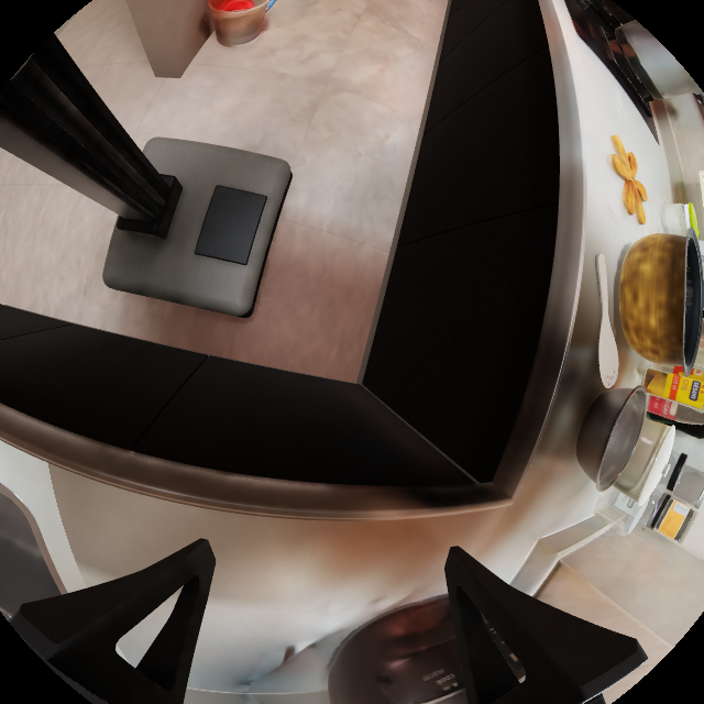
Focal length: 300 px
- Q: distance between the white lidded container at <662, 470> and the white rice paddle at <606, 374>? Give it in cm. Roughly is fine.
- 29 cm
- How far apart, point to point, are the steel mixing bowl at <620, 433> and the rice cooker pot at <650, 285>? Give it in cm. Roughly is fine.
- 27 cm
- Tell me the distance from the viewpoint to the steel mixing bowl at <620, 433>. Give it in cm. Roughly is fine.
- 37 cm
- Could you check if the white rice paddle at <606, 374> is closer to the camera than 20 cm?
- No
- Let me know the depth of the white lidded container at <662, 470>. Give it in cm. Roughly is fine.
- 32 cm
